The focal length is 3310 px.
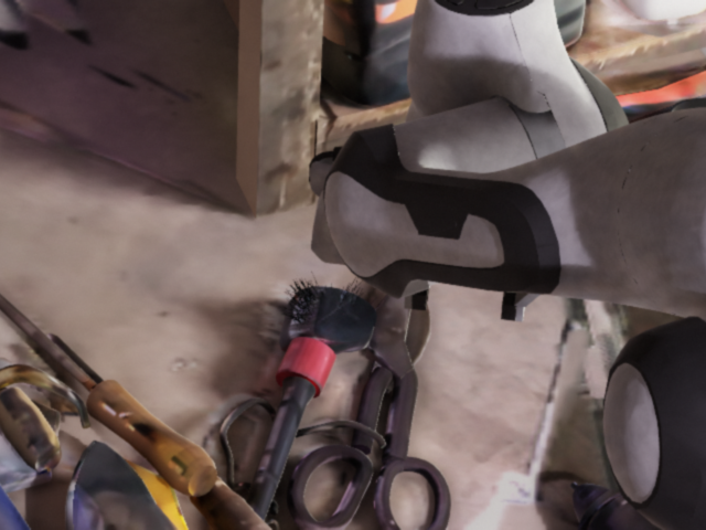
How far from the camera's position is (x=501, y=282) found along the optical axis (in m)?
1.781

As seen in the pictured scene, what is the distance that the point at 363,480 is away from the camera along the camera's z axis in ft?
7.250

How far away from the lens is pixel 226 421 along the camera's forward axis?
2230 mm

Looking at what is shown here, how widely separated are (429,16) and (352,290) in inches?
15.22

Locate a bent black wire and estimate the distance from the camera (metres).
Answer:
[222,434], 2.222 metres

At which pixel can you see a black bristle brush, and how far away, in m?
(311, 347), 2.261 m

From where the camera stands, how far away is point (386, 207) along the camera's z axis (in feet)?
6.145

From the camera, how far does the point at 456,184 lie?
1.803 metres

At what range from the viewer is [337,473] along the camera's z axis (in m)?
2.225

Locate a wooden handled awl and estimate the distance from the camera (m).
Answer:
[103,406], 2.202 m

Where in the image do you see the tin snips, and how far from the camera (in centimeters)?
(404, 340), 228.9 centimeters

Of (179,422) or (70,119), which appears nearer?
(179,422)

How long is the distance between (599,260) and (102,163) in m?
0.755

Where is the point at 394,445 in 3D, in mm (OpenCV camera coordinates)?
(28, 121, 2226)

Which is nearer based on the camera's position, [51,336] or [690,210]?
[690,210]

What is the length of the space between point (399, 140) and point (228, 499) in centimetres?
35.1

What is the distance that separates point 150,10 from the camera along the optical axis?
2518mm

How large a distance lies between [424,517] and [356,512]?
0.045 meters

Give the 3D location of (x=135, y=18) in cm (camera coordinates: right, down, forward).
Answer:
(-16.5, -18.7, 251.1)

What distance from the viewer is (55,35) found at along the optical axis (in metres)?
2.495

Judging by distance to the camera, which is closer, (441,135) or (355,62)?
(441,135)
